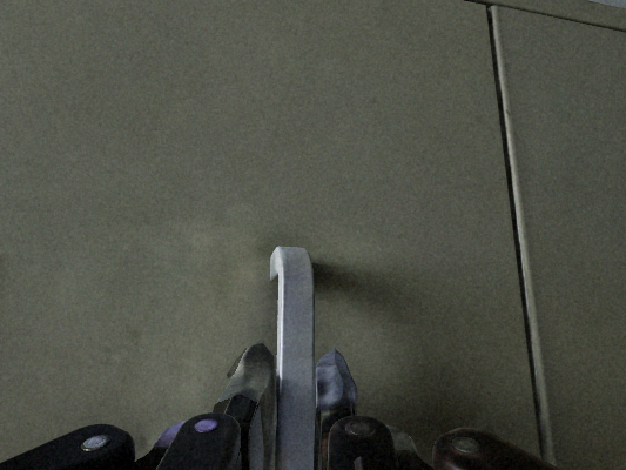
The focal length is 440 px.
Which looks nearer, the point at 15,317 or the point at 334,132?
the point at 15,317

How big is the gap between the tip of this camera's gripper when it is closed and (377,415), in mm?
33

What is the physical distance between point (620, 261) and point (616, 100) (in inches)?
3.18

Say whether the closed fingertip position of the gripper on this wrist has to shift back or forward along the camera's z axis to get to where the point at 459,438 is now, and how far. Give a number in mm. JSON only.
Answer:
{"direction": "back", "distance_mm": 50}

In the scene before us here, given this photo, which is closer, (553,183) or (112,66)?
(112,66)

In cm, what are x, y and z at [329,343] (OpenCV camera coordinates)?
(0.6, 3.6, 14.9)

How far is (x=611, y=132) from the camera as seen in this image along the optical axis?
7.98 inches

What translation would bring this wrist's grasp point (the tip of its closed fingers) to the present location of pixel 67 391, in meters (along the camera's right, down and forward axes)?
(-0.067, 0.000, 0.000)

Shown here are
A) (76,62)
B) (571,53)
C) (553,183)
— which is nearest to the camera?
(76,62)

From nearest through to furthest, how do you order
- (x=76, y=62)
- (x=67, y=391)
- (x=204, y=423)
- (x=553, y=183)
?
(x=204, y=423) < (x=67, y=391) < (x=76, y=62) < (x=553, y=183)

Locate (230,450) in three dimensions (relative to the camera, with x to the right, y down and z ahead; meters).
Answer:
(-0.014, 0.037, 0.077)

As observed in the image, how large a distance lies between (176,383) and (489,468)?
0.314ft

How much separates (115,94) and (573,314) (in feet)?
0.62

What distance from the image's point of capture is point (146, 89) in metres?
0.16

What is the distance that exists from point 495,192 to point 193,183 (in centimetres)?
11.8

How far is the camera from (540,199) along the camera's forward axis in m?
0.18

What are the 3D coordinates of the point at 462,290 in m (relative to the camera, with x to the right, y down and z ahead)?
(0.056, 0.021, 0.165)

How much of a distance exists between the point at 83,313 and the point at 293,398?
0.07 meters

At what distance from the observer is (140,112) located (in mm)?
156

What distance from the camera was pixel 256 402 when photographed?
9.8 centimetres

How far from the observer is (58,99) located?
0.496 feet

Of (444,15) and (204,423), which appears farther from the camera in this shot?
(444,15)

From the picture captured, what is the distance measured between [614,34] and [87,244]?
0.26 meters

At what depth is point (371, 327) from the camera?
0.503 feet

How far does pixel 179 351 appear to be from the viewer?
138 mm

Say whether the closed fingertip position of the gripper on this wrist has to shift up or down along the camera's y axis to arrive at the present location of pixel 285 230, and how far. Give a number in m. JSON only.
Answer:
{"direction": "up", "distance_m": 0.047}

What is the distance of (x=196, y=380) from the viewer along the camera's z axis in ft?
0.45
